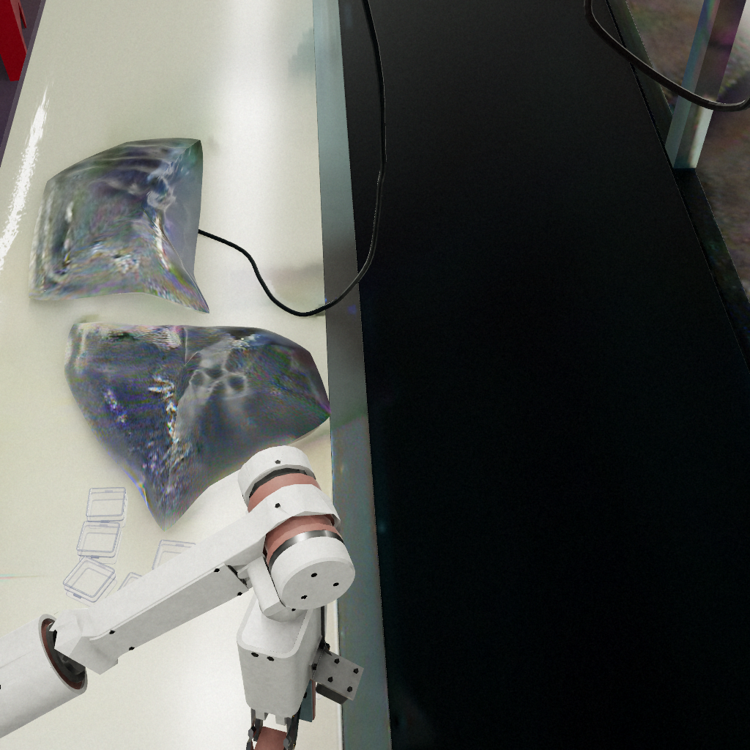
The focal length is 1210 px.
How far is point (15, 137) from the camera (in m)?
1.69
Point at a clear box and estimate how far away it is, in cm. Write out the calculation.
Position in the image: (99, 535)
Edge pixels: (78, 539), (120, 544)
Apparent size = √((120 − 78)² + (544 − 539)²) = 42 px
Physical size ≈ 4.1 cm
Depth = focal length × physical size ÷ apparent size = 1210 × 4.1 ÷ 42 = 118.1 cm
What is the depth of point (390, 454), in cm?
130.1
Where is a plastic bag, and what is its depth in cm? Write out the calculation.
Position in the image: (104, 239)
Edge pixels: (35, 225), (199, 225)
Apparent size = 199 − 35 = 164 px
Physical size ≈ 21.6 cm
Depth = focal length × physical size ÷ apparent size = 1210 × 21.6 ÷ 164 = 159.4 cm
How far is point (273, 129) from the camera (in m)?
1.71
